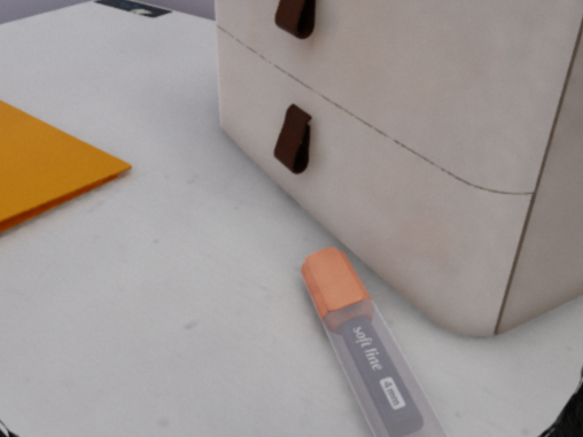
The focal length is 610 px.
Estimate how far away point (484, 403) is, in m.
0.25
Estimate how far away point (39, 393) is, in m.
0.25
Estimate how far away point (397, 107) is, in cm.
26.3
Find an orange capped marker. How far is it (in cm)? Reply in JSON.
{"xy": [362, 341], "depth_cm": 25.3}
